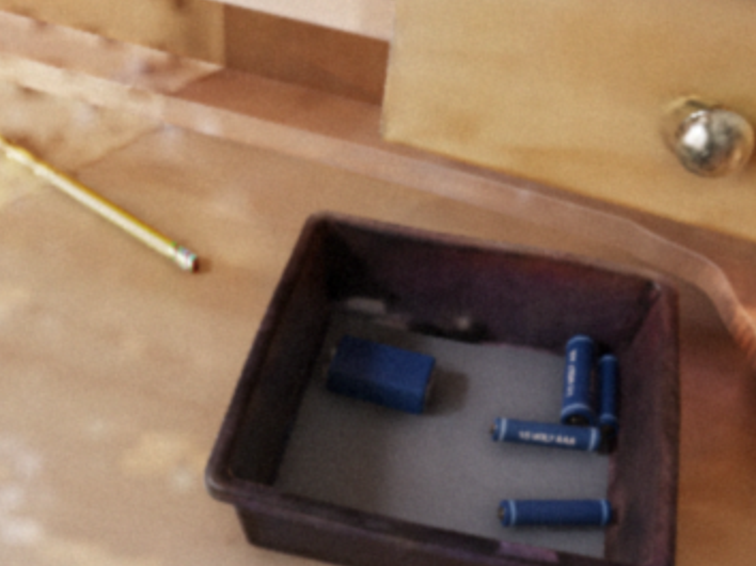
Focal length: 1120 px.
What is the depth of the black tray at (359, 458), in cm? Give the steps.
Actual span: about 17.2 cm
Edges: (243, 363), (678, 458)
Apparent span = sqrt((678 - 243)^2 + (458 - 363)^2) = 445 px
Distance = focal length * actual span / apparent span = 1120 * 17.2 / 445 = 43.3 cm
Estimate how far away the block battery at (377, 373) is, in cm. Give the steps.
Actual span: about 4.7 cm
Edges: (328, 360), (431, 387)
Apparent span = sqrt((431 - 328)^2 + (387 - 360)^2) = 106 px
Distance = focal length * actual span / apparent span = 1120 * 4.7 / 106 = 49.7 cm
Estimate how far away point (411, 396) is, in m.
0.492
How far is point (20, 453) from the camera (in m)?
0.472
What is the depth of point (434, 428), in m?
0.494
